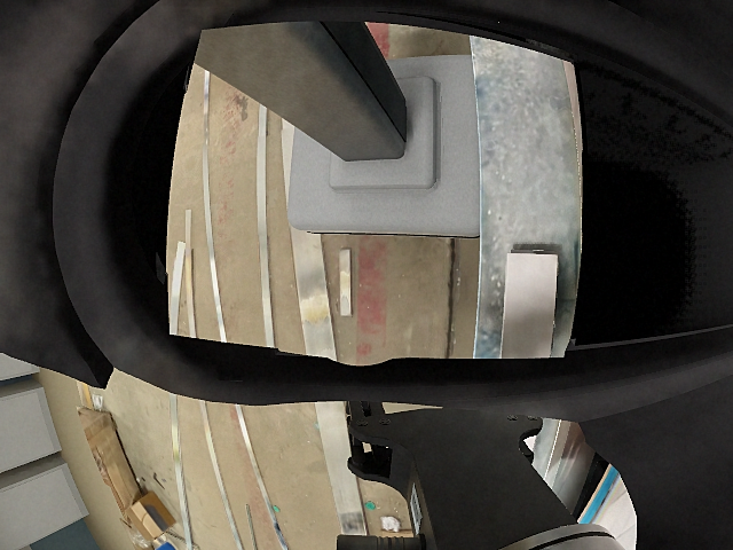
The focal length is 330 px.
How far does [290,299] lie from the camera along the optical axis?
1.232m

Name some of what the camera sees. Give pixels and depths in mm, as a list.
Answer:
- long silver strip (228, 512): 1451 mm
- long thin strip (263, 221): 1251 mm

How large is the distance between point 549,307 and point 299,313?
1.071 metres

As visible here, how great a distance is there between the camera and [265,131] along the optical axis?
4.067 feet

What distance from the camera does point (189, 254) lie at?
1400mm

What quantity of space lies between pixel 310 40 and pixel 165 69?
37.4 centimetres

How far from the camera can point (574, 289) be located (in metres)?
0.235

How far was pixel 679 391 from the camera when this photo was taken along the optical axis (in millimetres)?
13

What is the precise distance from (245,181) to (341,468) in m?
1.248

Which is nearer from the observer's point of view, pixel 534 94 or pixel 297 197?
pixel 534 94

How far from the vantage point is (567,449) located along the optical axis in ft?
0.696

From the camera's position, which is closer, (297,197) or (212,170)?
(297,197)

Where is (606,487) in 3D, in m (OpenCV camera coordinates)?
(0.116, 0.103, 0.107)

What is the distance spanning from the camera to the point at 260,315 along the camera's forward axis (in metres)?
1.281

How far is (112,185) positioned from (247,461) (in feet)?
5.645

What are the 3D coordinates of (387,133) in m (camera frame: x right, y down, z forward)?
(0.041, -0.271, 0.593)

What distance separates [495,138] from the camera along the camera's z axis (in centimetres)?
25.0

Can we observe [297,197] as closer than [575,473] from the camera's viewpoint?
No
